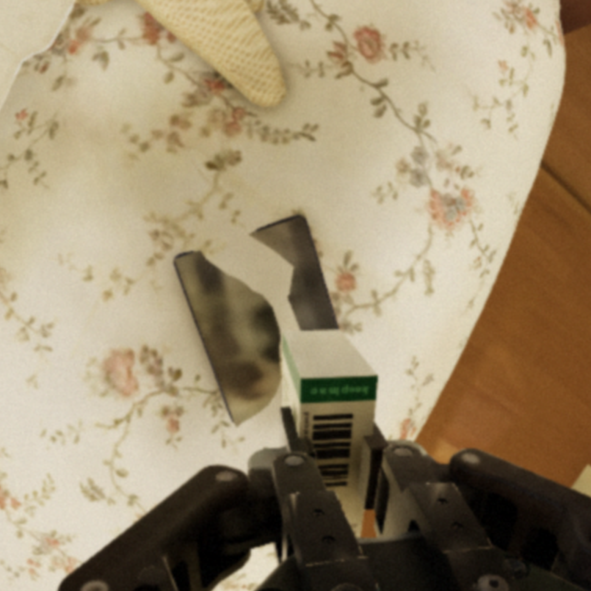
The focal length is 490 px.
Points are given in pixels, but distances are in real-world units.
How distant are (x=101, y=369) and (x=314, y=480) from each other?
23.0 cm

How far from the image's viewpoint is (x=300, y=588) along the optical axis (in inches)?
3.09

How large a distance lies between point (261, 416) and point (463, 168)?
21.8cm

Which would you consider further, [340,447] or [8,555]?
[8,555]

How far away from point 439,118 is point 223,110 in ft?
0.465

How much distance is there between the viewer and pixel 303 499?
97mm

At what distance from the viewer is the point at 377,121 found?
302 mm

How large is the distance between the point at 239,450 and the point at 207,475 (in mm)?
209

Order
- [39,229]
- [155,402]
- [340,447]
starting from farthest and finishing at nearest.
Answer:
[155,402] → [39,229] → [340,447]

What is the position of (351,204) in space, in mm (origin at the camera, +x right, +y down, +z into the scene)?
(36, -58, 306)

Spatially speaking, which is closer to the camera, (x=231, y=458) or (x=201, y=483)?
(x=201, y=483)

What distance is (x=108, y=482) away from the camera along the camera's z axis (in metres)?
0.308

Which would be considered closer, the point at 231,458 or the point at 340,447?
the point at 340,447

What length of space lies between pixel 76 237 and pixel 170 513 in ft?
0.775

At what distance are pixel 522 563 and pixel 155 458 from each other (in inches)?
10.79

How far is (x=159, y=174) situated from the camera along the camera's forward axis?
282 mm

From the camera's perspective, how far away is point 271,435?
315mm

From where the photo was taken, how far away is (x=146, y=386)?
0.306 meters

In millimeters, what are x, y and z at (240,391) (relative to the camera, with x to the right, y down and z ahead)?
(-35, 61, 308)

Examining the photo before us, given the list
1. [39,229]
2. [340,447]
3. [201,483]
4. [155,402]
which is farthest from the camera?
[155,402]

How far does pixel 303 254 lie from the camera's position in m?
0.299

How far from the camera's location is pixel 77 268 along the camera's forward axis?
291 mm

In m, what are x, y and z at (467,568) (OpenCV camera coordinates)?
(0.033, 0.047, 0.074)
